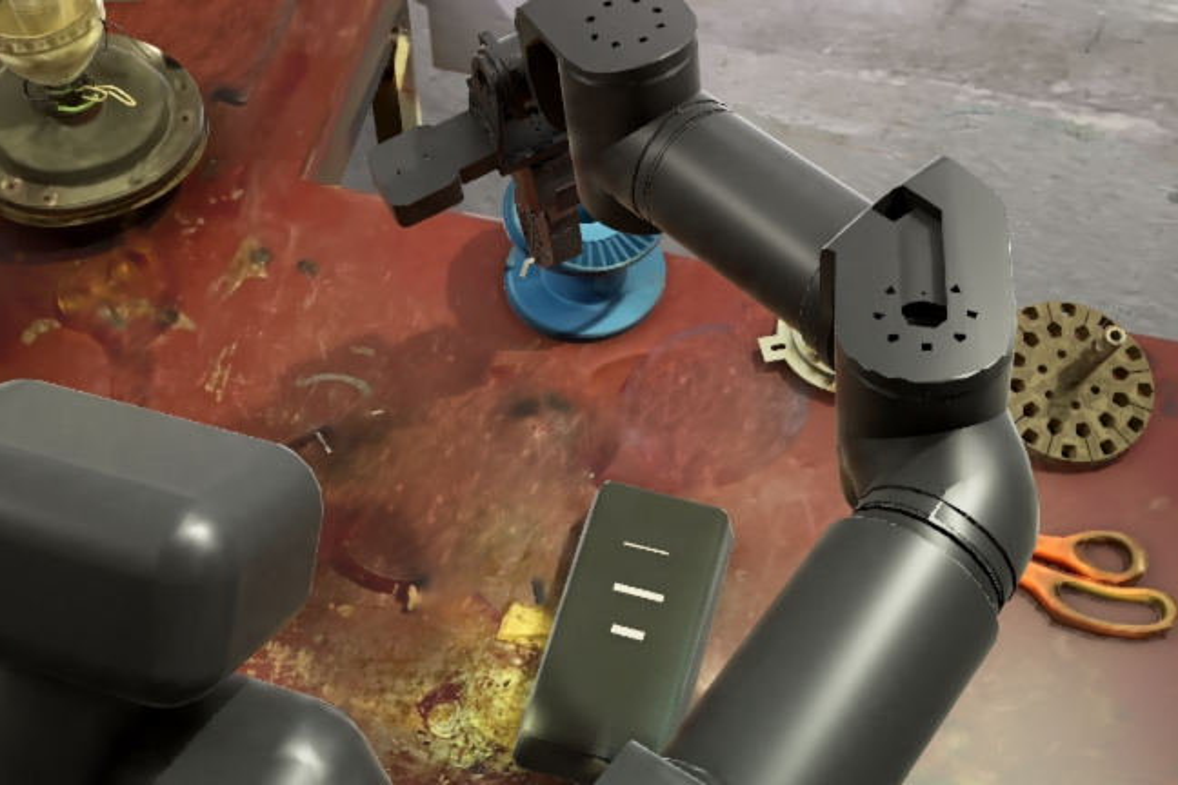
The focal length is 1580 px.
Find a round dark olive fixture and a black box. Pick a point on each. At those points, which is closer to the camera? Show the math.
Round dark olive fixture: at (117, 149), depth ≈ 131.7 cm
Black box: at (560, 731), depth ≈ 105.3 cm
Compare the depths: 105.3 < 131.7
Closer to the camera: black box
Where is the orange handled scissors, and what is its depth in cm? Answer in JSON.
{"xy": [1086, 575], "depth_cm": 115.6}
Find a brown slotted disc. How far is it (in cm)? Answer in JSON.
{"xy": [1077, 395], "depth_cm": 121.9}
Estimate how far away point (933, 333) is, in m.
0.674
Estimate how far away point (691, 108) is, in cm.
84.6
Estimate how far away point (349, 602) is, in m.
1.171
